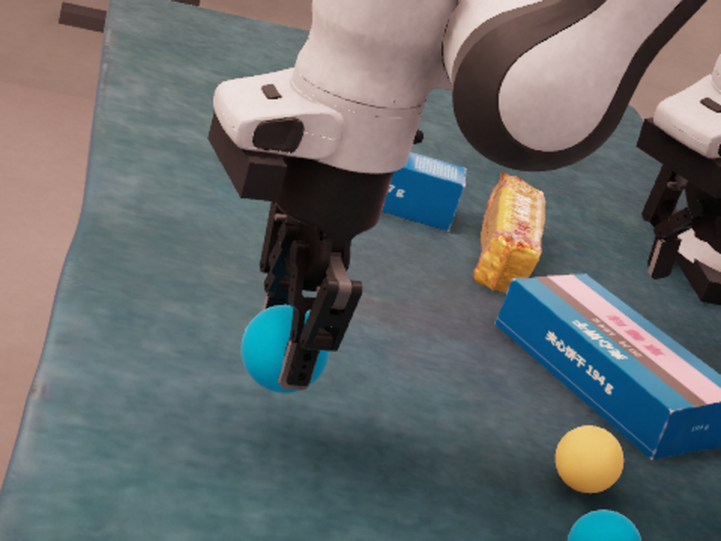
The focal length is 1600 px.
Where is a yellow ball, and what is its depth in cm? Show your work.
Location: (589, 445)
Endpoints: (555, 459), (623, 459)
Size in pixels = 623 - 555 = 68 px
True size: about 4.9 cm
Distance from the camera = focal length * true size / size in pixels = 1600 * 4.9 / 68 = 115.3 cm
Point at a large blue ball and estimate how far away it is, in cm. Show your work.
Location: (268, 340)
Endpoints: (265, 309), (272, 390)
Size in pixels = sqrt((272 - 265)^2 + (390 - 309)^2) = 81 px
True size: about 5.7 cm
Distance from the camera = focal length * true size / size in pixels = 1600 * 5.7 / 81 = 112.6 cm
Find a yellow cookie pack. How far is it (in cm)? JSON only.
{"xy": [506, 253], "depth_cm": 144.1}
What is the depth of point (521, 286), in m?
1.374
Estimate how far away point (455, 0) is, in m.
0.994
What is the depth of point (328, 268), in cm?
105.1
